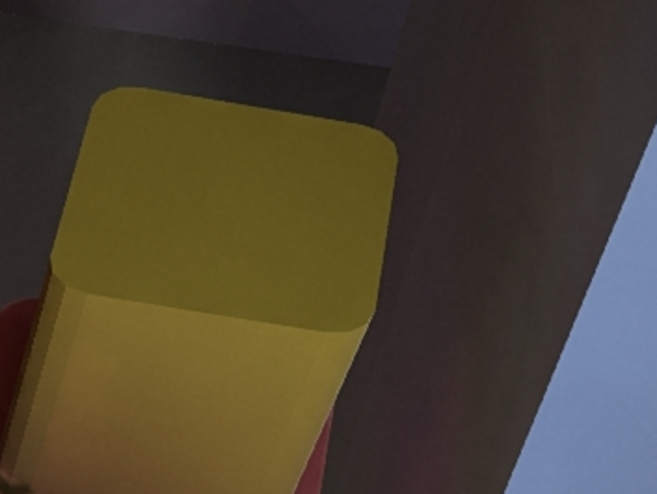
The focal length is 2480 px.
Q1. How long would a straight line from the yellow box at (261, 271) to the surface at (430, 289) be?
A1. 31 centimetres

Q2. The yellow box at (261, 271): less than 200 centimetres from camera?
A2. yes

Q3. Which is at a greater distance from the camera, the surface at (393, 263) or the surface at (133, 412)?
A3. the surface at (393, 263)

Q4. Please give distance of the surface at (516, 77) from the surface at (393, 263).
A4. 31 centimetres

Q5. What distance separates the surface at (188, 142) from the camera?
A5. 122 centimetres

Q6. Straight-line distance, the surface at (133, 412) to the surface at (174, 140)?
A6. 13 centimetres

